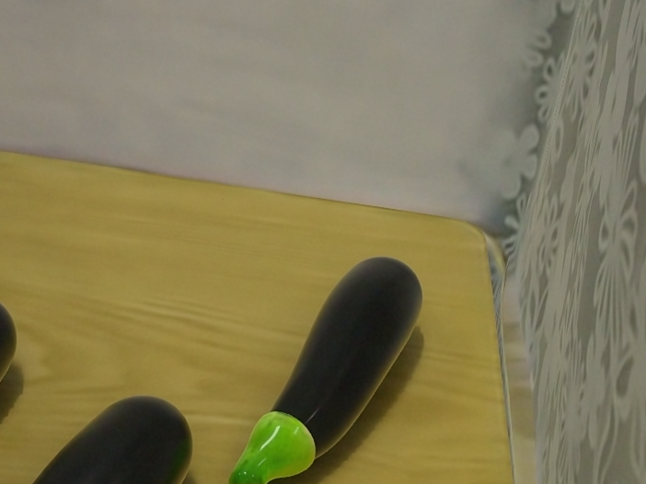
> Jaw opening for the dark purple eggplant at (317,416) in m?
0.034 metres
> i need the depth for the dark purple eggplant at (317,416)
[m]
0.418 metres
